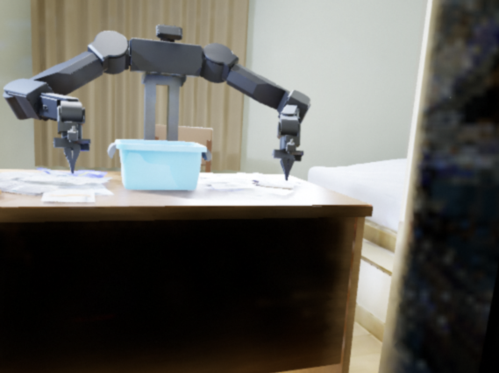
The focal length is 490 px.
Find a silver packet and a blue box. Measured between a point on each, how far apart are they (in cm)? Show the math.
Silver packet: pixel (68, 180), depth: about 129.2 cm
Blue box: pixel (171, 164), depth: about 137.8 cm
Gap in the image plane: about 25.4 cm
Depth gap = 137.8 - 129.2 = 8.6 cm
Total distance = sqrt(gap in the image plane^2 + depth gap^2) = sqrt(25.4^2 + 8.6^2) = 26.8 cm
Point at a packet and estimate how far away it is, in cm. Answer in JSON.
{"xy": [72, 193], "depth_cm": 122.3}
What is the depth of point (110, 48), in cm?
178.6
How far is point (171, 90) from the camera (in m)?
2.02
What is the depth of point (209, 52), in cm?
192.3
